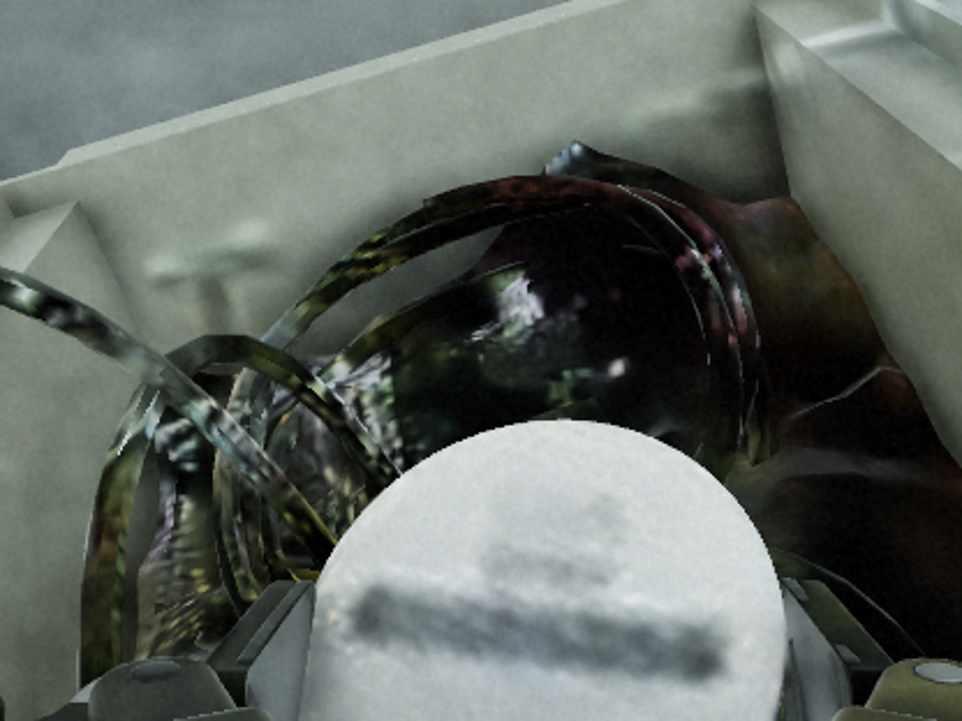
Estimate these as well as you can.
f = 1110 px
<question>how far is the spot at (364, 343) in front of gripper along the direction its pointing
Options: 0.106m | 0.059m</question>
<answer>0.106m</answer>
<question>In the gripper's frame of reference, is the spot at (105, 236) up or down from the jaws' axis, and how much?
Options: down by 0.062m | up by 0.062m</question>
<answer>up by 0.062m</answer>
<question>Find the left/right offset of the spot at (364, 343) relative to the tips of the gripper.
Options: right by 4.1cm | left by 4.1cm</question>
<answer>left by 4.1cm</answer>
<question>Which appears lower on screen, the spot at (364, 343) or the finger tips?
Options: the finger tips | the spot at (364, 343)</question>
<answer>the finger tips</answer>
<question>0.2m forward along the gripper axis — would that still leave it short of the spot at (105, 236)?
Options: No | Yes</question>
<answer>No</answer>
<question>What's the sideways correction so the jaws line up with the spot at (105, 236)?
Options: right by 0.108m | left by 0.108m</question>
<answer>left by 0.108m</answer>
